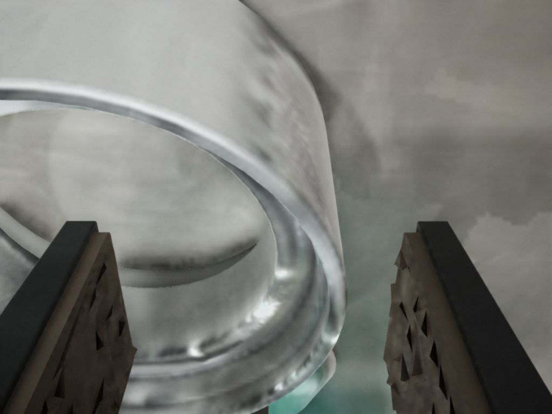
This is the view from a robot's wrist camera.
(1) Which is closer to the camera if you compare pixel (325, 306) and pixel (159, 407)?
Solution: pixel (325, 306)
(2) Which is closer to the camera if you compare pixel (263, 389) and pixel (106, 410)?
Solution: pixel (106, 410)
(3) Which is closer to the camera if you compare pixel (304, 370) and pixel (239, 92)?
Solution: pixel (239, 92)
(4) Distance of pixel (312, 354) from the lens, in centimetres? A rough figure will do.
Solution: 8 cm
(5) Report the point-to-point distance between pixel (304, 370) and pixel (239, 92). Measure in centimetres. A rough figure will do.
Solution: 5 cm
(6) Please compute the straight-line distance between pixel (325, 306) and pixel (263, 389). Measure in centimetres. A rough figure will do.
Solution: 2 cm
